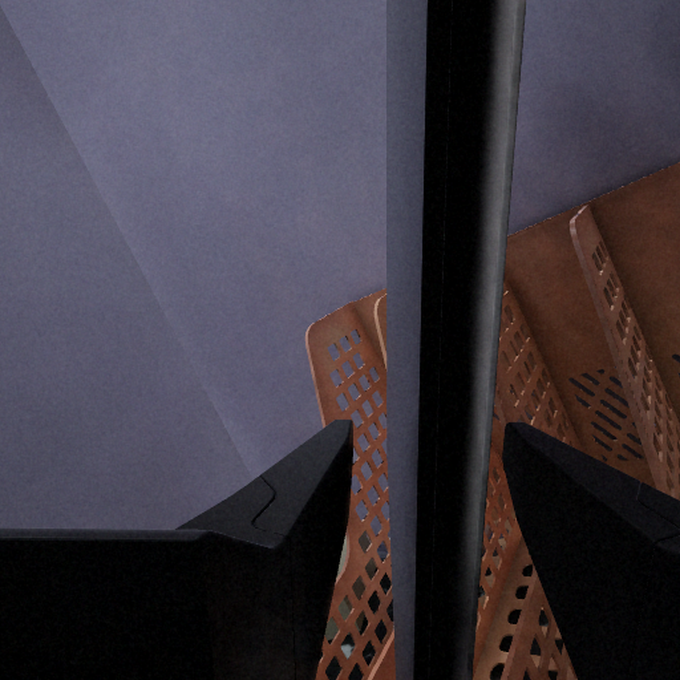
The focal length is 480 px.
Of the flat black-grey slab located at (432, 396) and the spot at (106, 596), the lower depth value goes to the spot at (106, 596).
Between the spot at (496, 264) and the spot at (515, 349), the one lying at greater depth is the spot at (515, 349).
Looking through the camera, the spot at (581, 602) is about 73 mm away.
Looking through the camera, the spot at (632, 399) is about 261 mm away.
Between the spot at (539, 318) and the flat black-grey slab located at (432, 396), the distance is 362 mm.
